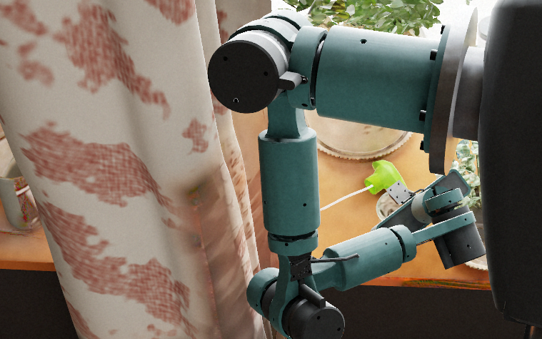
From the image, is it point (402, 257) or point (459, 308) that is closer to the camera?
point (402, 257)

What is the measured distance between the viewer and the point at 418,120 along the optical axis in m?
0.983

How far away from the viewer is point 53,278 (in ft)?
5.922

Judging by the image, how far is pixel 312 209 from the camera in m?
1.154

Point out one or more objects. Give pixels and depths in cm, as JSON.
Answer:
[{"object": "green spray nozzle", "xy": [388, 172], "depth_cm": 178.0}]

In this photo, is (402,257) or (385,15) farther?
(385,15)

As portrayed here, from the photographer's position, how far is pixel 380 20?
1.412 m

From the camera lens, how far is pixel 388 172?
177.9 centimetres

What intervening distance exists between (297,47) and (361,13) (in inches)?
18.68

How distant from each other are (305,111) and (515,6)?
945mm

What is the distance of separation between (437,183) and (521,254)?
624 mm

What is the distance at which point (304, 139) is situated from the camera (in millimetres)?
1125

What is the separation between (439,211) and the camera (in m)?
1.389

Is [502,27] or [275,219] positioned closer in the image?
[502,27]

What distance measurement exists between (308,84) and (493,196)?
21.0 centimetres

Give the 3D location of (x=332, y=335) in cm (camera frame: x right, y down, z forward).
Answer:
(7.1, 19.3, 118.2)

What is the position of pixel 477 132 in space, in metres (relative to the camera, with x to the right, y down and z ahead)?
(0.197, -0.035, 0.974)

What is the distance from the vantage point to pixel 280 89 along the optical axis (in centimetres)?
100.6
